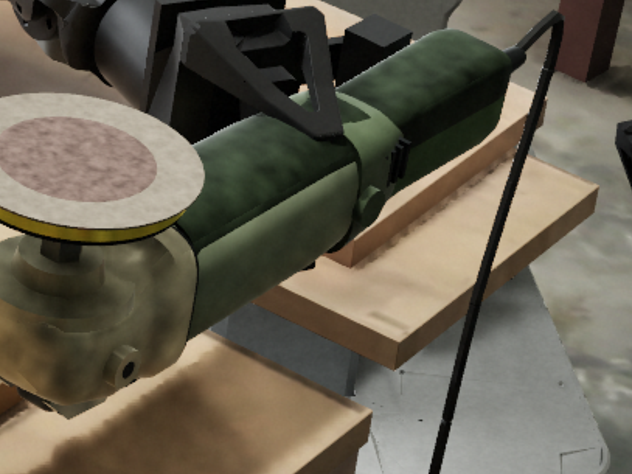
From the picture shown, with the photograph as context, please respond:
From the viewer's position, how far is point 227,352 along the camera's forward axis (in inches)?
59.86

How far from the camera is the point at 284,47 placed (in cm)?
150.5

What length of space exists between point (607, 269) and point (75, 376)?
2072 millimetres

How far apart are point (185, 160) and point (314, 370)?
137.3cm

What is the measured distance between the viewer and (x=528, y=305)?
9.397 ft

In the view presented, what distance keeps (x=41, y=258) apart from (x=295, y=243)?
143 mm

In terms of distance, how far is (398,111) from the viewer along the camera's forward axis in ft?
4.97

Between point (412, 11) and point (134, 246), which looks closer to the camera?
point (134, 246)

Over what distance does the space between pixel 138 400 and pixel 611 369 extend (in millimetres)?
1787

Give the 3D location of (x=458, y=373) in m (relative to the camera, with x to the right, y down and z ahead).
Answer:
(0.071, 0.068, 1.701)

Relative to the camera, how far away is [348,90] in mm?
1520

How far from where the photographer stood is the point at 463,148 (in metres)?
1.57

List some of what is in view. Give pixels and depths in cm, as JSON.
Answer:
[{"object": "sander cord", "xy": [547, 69], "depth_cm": 165.9}, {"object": "green sander", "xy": [92, 322], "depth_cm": 133.3}]

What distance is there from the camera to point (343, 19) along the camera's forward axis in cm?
193.7

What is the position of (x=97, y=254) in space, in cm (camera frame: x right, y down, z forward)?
(-8.6, 0.7, 135.1)

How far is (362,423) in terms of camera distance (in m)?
1.49

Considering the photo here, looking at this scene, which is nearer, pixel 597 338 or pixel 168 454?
pixel 168 454

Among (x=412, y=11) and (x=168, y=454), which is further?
(x=412, y=11)
